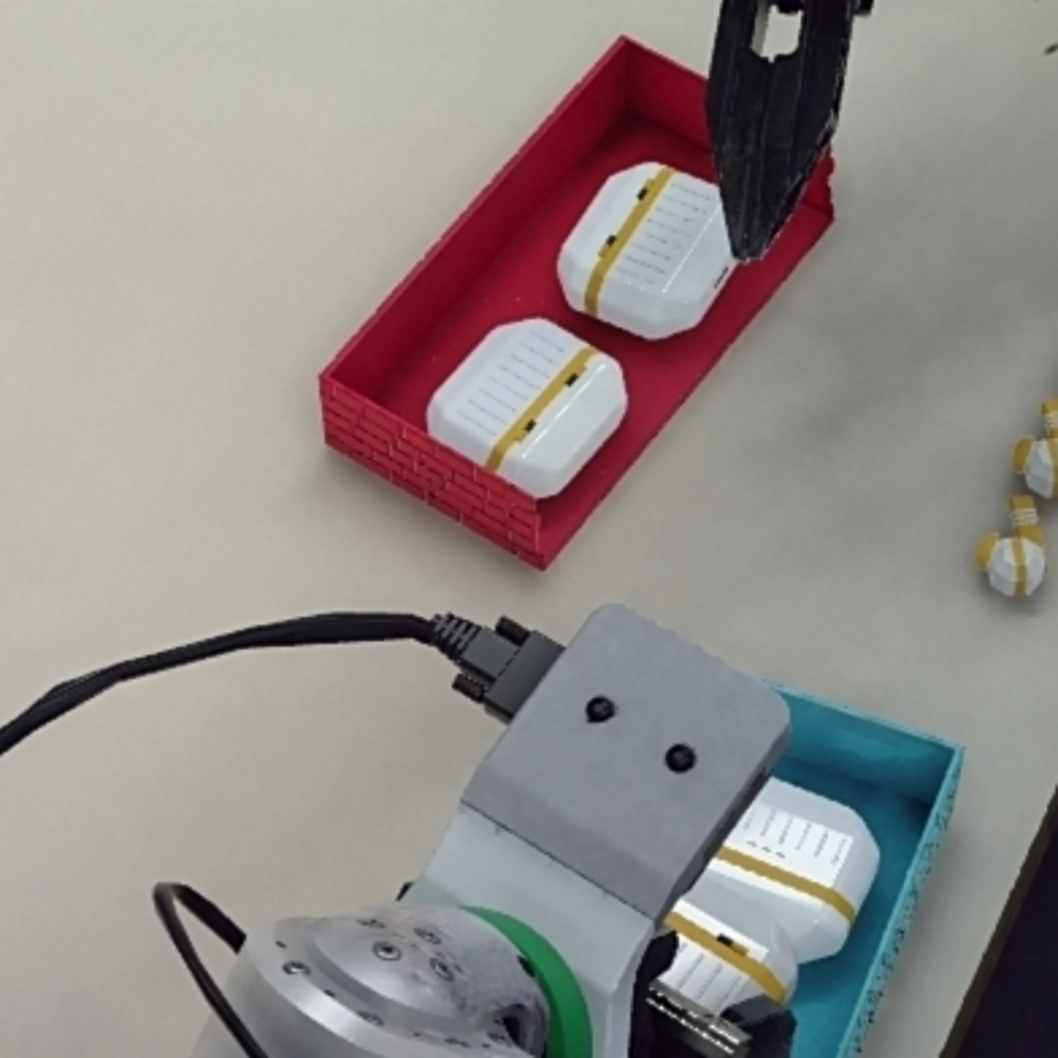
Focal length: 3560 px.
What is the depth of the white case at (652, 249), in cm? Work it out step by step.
Physical span ≈ 5.0 cm
Opposite edges: (607, 321), (698, 178)
Span in pixels = √((698 - 607)² + (321 - 178)²) = 169 px
Distance from the camera = focal length · physical span / span in pixels = 3560 · 5.0 / 169 = 105.3 cm
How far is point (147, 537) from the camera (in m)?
0.984
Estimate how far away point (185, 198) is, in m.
1.046
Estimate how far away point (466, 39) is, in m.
1.070
